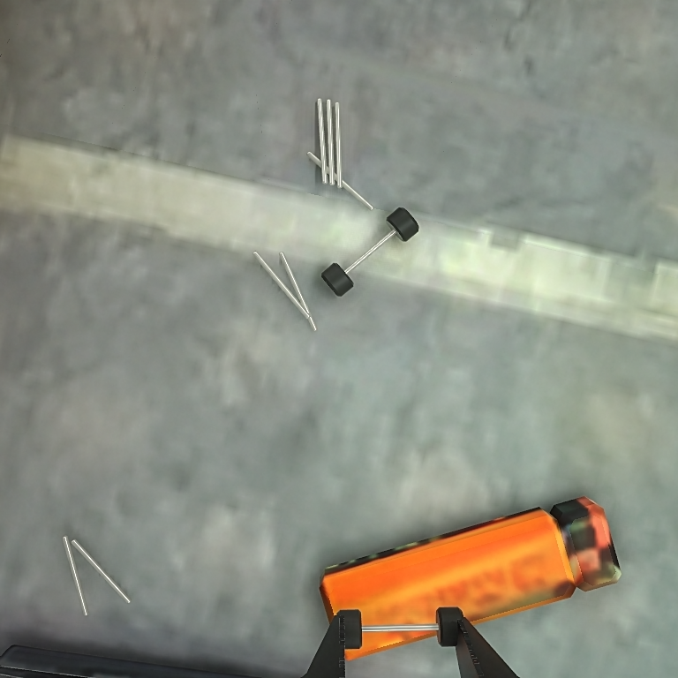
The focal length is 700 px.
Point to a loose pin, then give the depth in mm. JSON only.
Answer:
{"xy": [124, 595], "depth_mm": 202}

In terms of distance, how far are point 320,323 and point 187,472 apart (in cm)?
5.8

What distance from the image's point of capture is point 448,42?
198mm

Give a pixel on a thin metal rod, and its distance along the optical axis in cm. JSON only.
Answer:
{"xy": [355, 630], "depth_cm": 16.1}

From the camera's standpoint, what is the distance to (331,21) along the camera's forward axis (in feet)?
0.649

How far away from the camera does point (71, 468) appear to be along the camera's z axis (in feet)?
0.665

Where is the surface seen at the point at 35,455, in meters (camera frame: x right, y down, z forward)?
(-0.088, 0.034, 0.202)

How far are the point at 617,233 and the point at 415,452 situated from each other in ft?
0.281

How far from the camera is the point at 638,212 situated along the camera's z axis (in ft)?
0.656

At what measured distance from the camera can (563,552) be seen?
0.634 ft

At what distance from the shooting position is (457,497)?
20.4 centimetres

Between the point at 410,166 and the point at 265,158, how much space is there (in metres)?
0.042

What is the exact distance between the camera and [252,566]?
204mm

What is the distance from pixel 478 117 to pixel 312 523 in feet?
0.415

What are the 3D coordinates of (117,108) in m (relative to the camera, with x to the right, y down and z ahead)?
(-0.063, -0.066, 0.199)

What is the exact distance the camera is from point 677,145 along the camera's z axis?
0.199 metres
